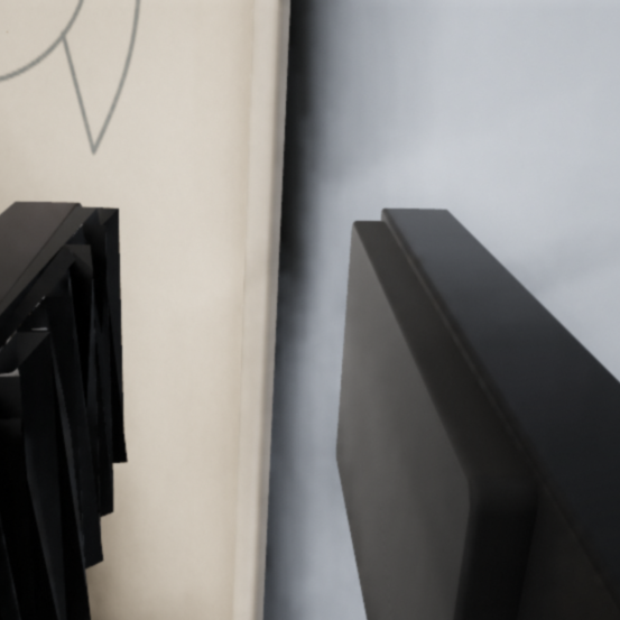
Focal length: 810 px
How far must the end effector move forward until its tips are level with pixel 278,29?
25 millimetres
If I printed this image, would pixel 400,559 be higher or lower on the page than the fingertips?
lower
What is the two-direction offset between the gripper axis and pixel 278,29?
6 millimetres right / 29 millimetres up
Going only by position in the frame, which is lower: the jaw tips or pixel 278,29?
the jaw tips
